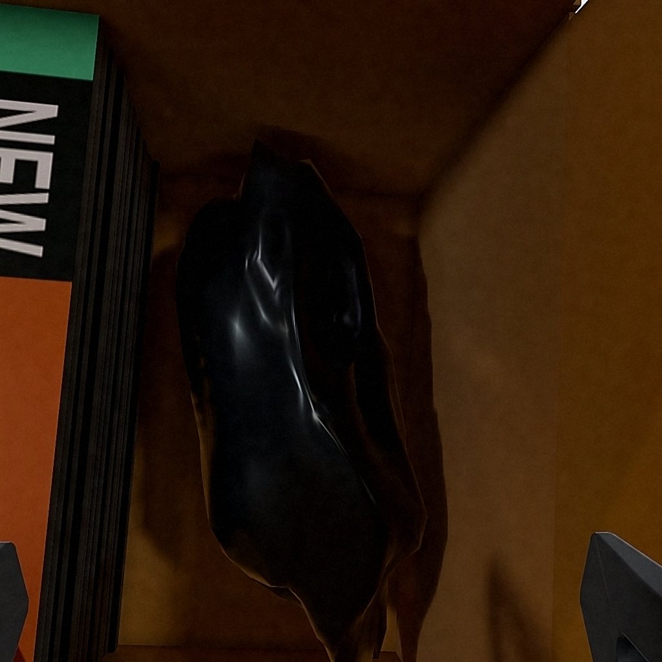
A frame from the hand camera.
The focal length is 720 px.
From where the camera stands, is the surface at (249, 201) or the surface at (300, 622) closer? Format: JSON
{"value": "surface at (249, 201)"}
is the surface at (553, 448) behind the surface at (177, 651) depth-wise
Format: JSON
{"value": false}
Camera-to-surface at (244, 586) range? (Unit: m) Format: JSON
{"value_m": 0.413}
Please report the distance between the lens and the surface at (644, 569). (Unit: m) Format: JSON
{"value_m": 0.094}
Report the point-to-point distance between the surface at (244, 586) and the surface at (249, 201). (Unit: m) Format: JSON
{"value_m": 0.224}
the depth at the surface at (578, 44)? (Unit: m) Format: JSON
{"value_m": 0.228}
